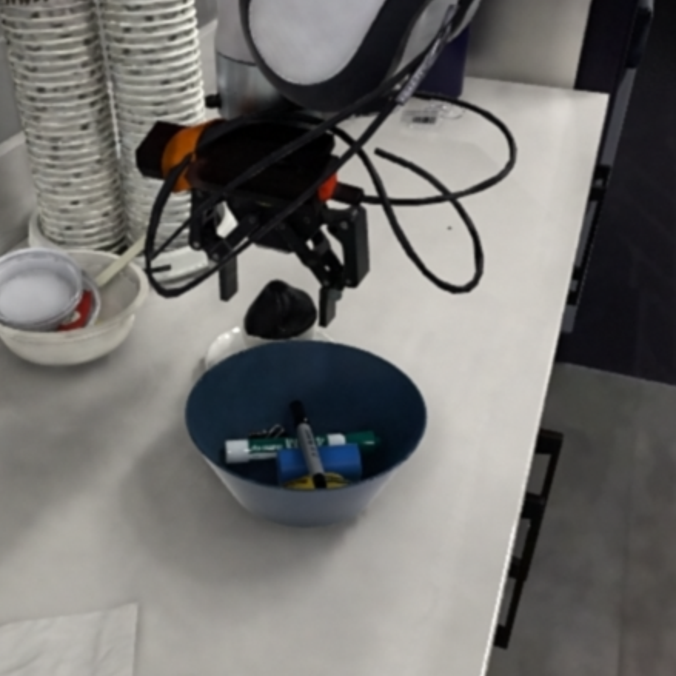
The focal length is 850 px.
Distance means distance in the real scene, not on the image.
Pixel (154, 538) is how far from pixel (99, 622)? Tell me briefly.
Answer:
Roughly 3.1 inches in a straight line.
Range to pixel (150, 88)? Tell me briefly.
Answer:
Close to 31.8 inches.
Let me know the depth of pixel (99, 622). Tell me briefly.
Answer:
21.0 inches.
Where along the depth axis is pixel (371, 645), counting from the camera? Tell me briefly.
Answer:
Roughly 20.9 inches from the viewpoint.
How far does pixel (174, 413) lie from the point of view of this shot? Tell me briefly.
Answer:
Around 28.2 inches.
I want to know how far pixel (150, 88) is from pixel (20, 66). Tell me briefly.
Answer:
~4.8 inches
